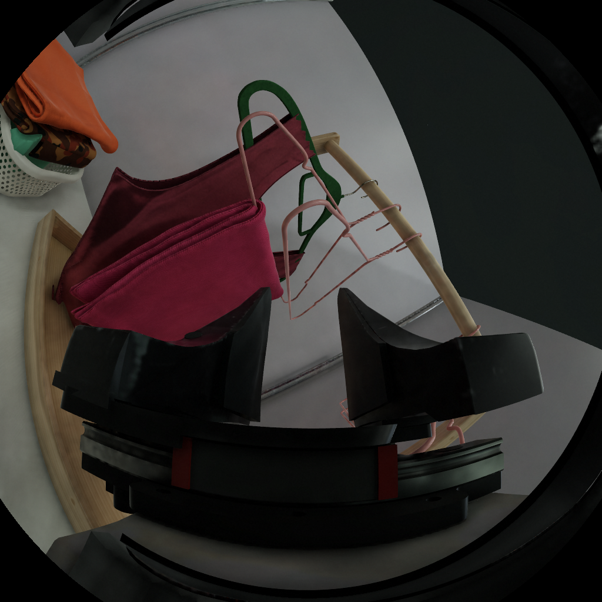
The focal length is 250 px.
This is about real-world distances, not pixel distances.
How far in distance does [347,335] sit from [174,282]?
0.20 m

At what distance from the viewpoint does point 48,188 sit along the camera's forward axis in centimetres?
24.1

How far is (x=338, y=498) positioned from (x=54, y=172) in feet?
1.58

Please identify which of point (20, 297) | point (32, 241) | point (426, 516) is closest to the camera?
point (426, 516)

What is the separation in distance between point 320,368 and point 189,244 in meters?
0.57

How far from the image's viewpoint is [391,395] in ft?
0.20

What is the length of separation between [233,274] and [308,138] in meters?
0.18

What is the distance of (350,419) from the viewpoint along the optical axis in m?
0.11

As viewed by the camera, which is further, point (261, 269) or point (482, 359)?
point (261, 269)

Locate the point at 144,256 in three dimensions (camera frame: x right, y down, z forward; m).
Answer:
(-0.150, -0.043, 0.203)

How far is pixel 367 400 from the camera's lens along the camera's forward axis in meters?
0.08

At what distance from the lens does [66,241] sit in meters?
0.31

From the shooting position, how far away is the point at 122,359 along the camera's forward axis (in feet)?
0.11

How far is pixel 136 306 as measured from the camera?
224 mm

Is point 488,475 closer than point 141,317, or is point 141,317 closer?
point 488,475

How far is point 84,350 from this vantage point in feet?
0.11

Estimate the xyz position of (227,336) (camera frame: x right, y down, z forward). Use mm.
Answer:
(-24, 12, 79)
